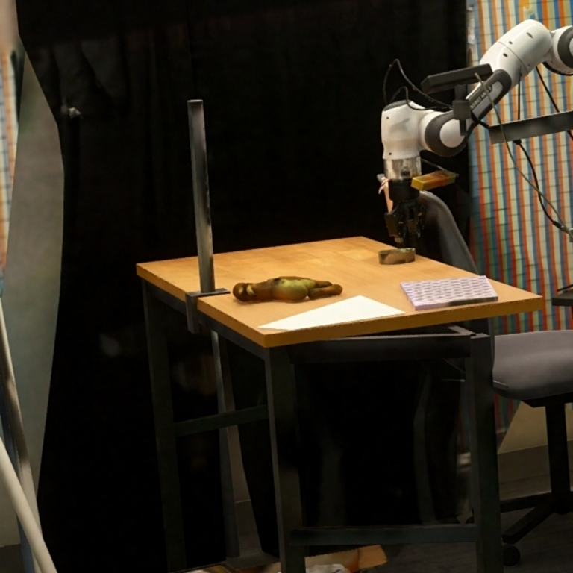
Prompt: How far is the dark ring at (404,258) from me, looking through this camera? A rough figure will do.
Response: about 492 cm

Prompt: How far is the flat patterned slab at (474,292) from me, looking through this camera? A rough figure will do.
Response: about 438 cm

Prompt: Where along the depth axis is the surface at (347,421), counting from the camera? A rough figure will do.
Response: about 578 cm

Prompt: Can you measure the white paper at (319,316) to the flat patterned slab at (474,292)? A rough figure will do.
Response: about 34 cm

